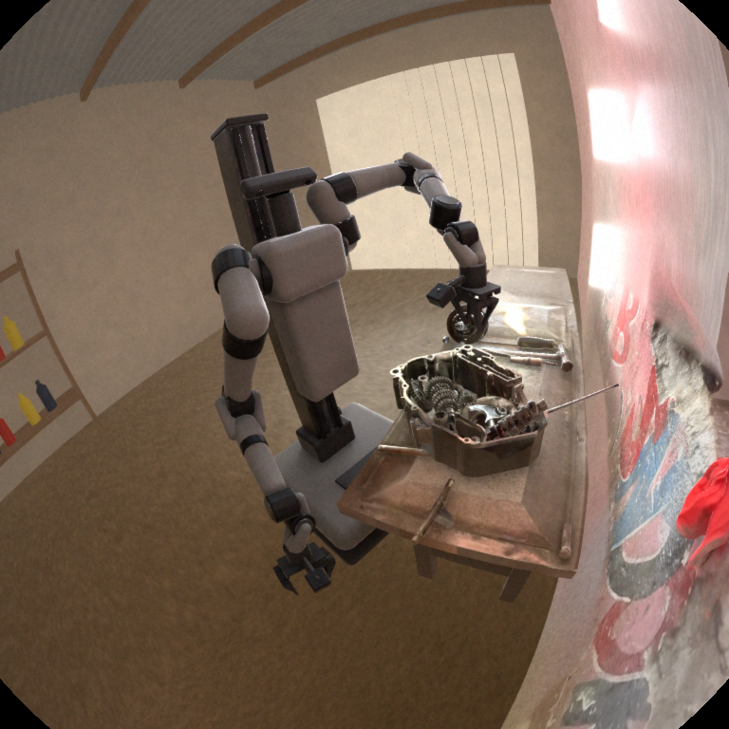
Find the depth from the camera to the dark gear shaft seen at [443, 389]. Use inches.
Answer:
24.3 inches
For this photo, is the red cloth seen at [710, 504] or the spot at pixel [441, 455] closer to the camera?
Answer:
The red cloth seen at [710, 504]
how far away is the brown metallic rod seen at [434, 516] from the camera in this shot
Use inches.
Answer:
18.5 inches
